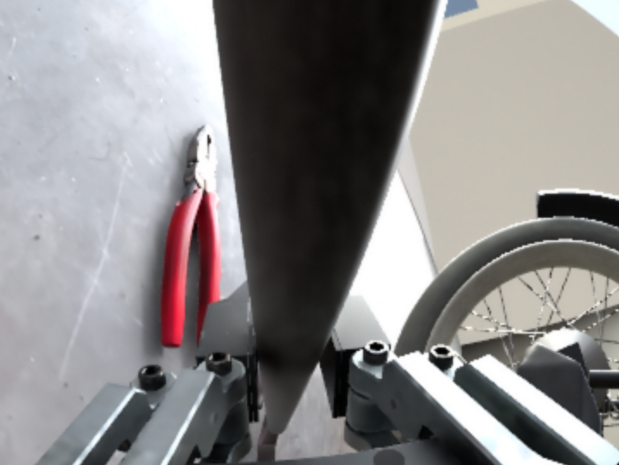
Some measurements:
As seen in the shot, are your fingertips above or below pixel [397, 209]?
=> below
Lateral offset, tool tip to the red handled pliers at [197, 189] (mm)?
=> left: 61 mm
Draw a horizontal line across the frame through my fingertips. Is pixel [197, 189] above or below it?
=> above
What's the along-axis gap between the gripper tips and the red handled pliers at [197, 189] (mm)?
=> 219 mm
